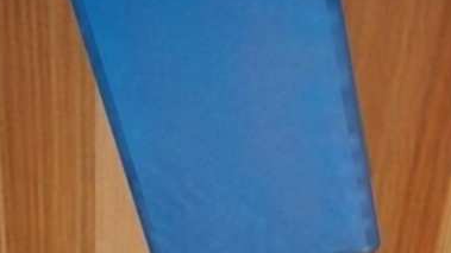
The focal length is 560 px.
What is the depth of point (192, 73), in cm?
6.1
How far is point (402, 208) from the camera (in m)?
0.192
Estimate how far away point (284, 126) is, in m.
0.063
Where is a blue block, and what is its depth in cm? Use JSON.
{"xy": [231, 58], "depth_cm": 6.1}
